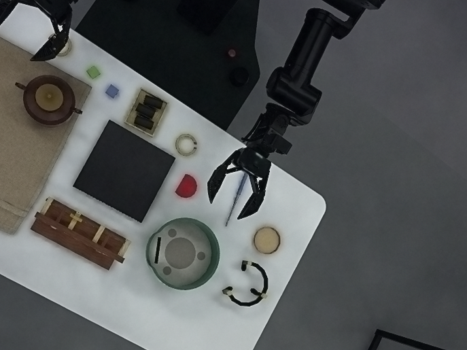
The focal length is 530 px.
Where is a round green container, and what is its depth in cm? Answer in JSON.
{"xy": [179, 253], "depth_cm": 132.7}
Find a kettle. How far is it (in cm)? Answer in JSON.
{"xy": [47, 94], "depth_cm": 118.1}
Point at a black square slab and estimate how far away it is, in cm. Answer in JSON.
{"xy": [139, 168], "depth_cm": 132.5}
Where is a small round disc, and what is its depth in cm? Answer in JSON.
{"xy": [266, 236], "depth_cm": 143.4}
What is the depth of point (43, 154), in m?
1.261
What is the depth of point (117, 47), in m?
1.770
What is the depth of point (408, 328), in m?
2.509
